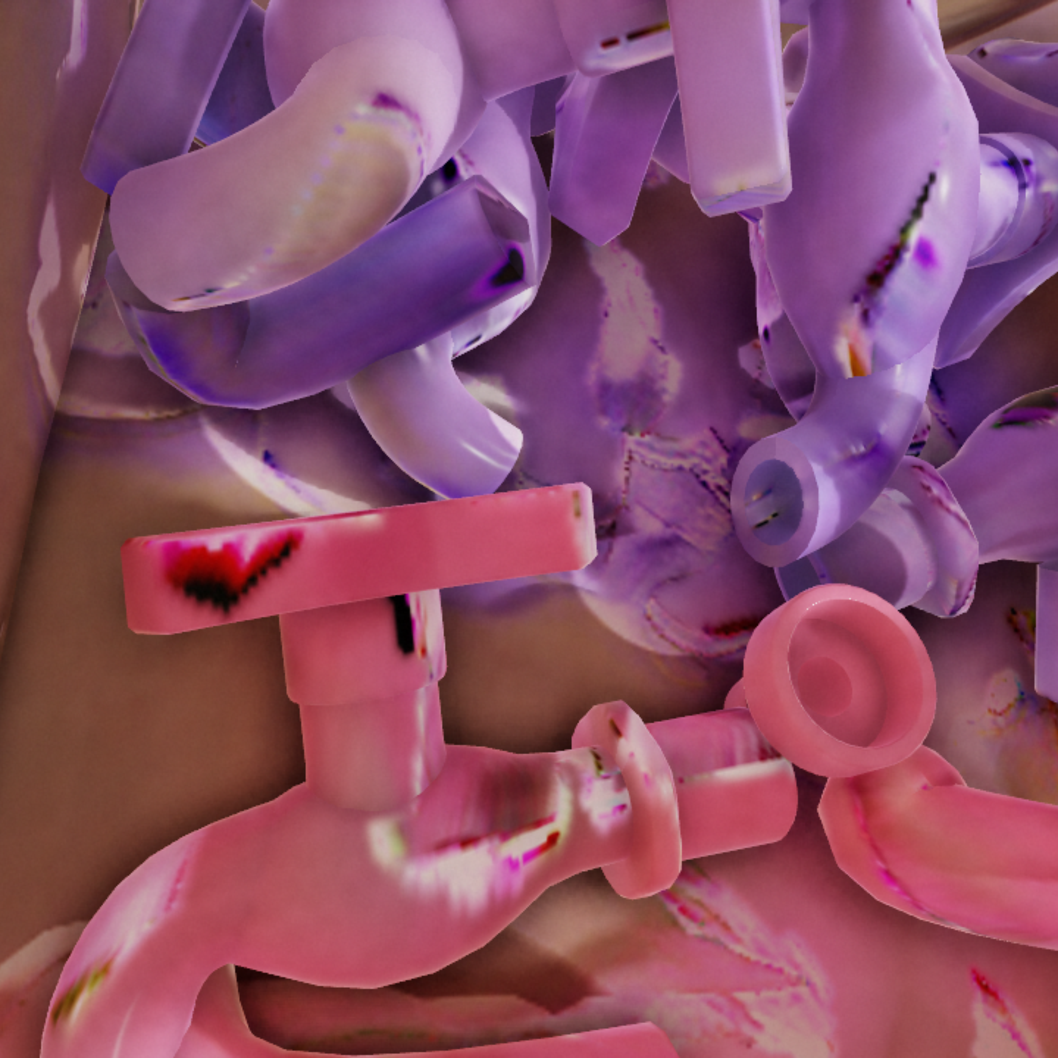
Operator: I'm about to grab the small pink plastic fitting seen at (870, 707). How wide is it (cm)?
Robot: about 2.5 centimeters
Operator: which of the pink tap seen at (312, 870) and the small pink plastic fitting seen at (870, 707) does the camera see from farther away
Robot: the small pink plastic fitting
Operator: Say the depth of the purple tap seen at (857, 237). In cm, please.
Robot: about 11.5 centimeters
